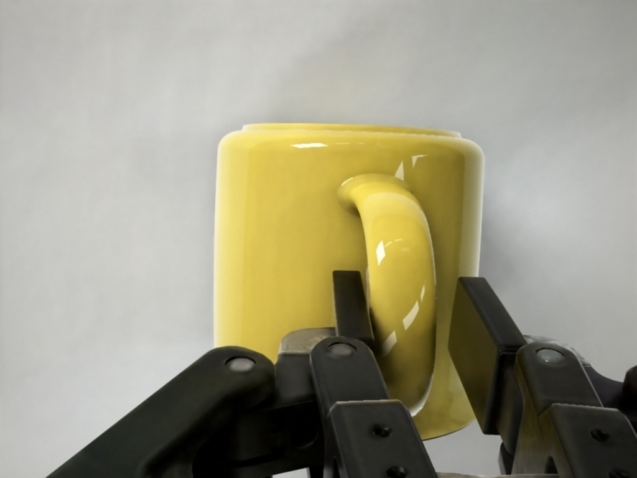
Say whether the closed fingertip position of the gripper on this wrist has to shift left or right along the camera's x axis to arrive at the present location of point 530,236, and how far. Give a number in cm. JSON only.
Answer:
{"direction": "right", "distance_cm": 6.4}

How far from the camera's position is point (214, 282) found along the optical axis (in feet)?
0.70

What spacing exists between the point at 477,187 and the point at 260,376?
111 millimetres

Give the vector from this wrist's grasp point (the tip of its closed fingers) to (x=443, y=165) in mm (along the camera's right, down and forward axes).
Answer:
(12, -38, 15)

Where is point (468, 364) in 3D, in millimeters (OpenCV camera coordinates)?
(34, 29, 154)

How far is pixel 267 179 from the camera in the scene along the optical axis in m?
0.19

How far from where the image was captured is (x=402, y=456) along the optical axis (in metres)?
0.09

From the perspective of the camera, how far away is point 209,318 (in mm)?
274

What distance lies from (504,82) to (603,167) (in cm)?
5.3

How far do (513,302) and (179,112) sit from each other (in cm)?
15.5

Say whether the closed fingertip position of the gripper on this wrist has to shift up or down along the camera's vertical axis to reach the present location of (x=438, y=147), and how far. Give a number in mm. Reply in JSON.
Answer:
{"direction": "up", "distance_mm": 43}

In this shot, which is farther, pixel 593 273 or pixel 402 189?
pixel 593 273

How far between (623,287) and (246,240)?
0.17 meters

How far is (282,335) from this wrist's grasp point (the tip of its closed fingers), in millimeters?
38

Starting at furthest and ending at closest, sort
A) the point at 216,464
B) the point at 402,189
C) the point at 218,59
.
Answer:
1. the point at 218,59
2. the point at 402,189
3. the point at 216,464

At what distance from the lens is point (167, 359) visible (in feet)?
0.91

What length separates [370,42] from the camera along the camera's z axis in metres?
0.26

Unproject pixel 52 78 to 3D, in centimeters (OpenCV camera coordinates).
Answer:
(-10.0, -6.1, 25.4)

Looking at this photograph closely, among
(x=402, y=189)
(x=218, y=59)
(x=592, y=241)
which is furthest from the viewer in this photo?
(x=592, y=241)

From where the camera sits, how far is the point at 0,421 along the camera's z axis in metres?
0.28

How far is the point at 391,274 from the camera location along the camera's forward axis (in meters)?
0.15

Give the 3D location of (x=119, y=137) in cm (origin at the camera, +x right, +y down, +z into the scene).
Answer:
(-7.7, -3.9, 25.9)

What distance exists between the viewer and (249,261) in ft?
0.63

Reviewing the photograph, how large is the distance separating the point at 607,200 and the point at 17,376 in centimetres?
25.0

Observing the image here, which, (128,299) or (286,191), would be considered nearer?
(286,191)
